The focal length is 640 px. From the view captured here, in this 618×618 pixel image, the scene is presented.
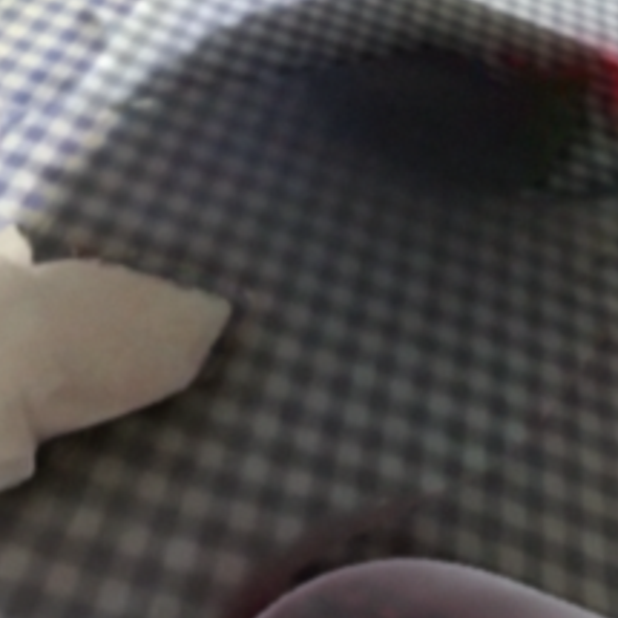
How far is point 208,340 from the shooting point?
0.621 feet

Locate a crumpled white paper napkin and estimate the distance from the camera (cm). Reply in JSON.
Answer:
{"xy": [90, 346], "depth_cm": 16.4}

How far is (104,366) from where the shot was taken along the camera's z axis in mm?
164

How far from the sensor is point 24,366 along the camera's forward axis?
15.6cm

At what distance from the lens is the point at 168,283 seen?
191mm

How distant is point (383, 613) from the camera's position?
0.433 ft
